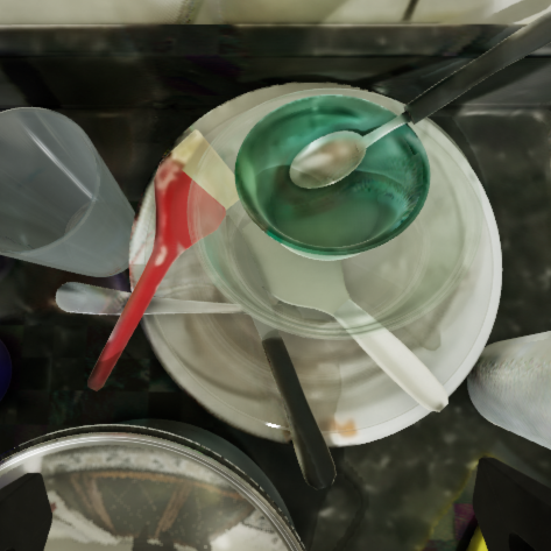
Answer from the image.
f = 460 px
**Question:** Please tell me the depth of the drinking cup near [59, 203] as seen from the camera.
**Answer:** 34.8 cm.

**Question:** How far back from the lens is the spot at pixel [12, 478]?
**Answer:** 22.9 cm.

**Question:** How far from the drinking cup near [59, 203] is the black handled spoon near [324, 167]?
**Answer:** 20.1 cm.

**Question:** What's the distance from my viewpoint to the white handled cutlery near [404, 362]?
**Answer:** 29.6 cm.

